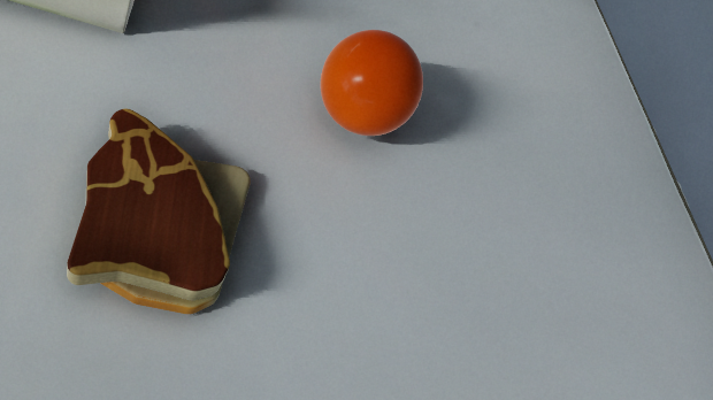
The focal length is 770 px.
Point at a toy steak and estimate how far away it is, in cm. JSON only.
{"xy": [182, 255], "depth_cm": 30.2}
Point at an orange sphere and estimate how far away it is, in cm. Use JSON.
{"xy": [365, 102], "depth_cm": 35.4}
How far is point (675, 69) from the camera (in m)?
0.440
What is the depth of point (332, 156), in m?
0.376
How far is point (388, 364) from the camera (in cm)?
32.3
